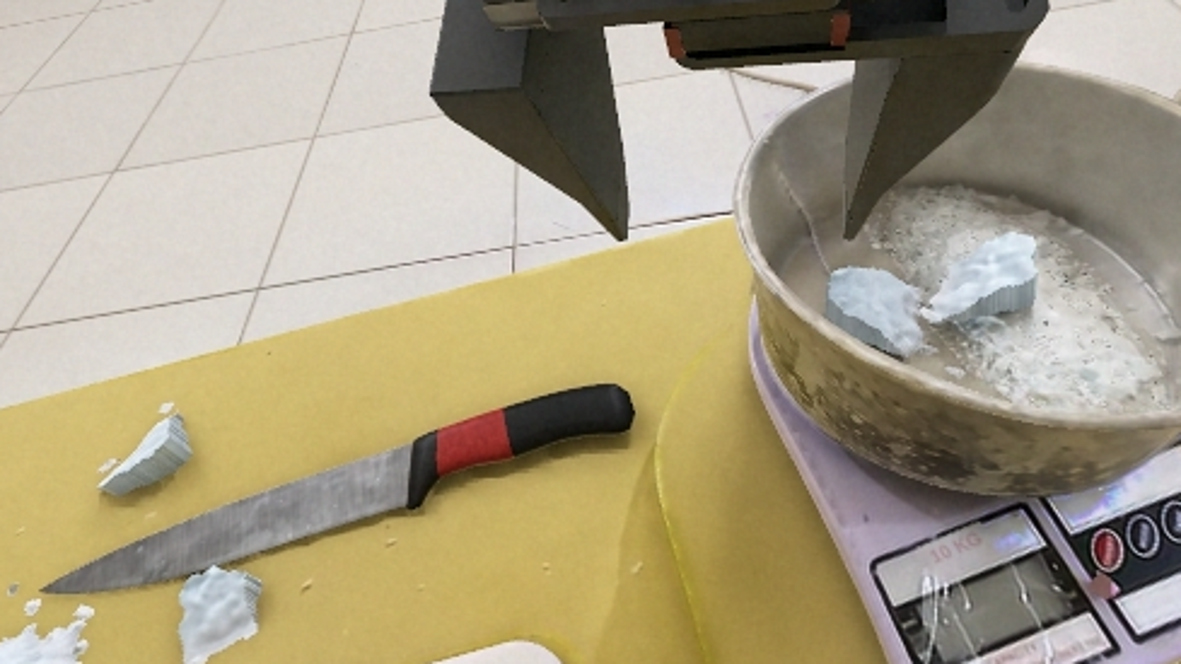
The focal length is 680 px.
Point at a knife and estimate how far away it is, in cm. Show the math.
Pixel: (387, 484)
Edge pixels: (75, 593), (630, 396)
Size in the image = sqrt((630 - 75)^2 + (593 - 396)^2) = 589 px
Physical size: about 27.9 cm
Depth = focal length * physical size / size in the image = 680 * 27.9 / 589 = 32.2 cm
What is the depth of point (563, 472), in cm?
33.3
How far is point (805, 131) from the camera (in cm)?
31.7
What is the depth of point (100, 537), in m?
0.344
